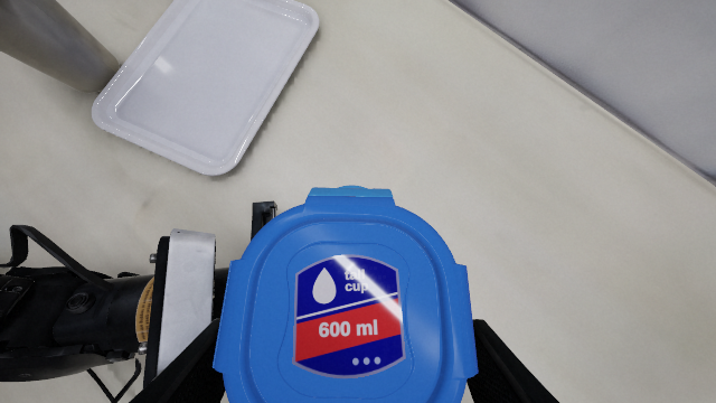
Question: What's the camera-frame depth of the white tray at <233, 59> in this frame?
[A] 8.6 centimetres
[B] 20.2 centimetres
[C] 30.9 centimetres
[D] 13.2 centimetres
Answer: C

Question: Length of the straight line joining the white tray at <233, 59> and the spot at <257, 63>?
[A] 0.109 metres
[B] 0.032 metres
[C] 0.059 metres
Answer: B

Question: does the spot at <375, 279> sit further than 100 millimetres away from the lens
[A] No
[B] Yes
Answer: A

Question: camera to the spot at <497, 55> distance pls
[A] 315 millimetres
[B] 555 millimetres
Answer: A

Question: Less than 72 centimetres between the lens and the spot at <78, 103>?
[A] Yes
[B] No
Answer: A

